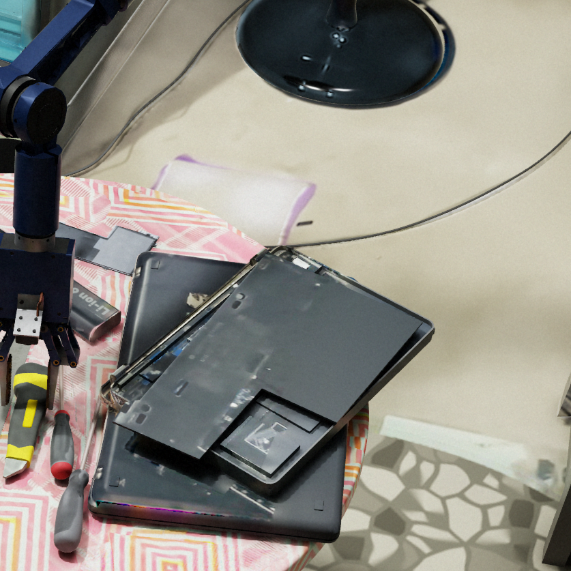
Question: I want to know how far the spot at pixel (x=127, y=418) is from the camera.
Answer: 2.25m

Question: 5m — is the dark grey handled screwdriver near (x=74, y=501) closer than that to the camera? Answer yes or no.
Answer: yes

Question: What's the z-distance of the black laptop near (x=128, y=469) from the camera?
Answer: 2.24m

